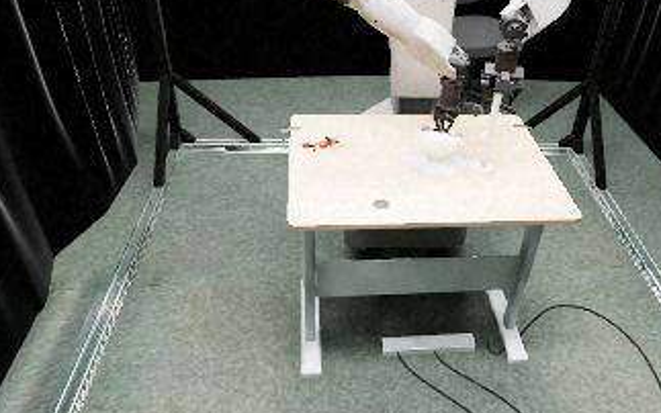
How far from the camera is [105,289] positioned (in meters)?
2.216

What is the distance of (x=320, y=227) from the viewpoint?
1485 millimetres

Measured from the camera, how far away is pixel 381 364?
191.1 cm

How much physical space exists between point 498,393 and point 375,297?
0.567m

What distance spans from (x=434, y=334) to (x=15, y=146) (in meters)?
1.594

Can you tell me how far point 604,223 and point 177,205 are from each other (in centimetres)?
191.6

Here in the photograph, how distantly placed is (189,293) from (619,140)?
2.423 meters

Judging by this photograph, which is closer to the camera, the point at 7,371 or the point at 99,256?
the point at 7,371

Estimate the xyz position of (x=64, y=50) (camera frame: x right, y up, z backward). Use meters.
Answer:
(-0.968, 0.575, -2.209)

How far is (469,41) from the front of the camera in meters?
2.965

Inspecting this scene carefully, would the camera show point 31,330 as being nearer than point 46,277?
Yes

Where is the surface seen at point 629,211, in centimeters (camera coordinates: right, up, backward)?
(139.3, -2.5, -256.9)

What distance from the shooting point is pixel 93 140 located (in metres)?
2.452

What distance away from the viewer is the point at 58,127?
2260 millimetres

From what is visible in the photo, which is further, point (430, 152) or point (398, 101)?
point (398, 101)

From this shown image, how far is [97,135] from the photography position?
8.121 feet

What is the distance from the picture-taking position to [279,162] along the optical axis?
9.552 feet
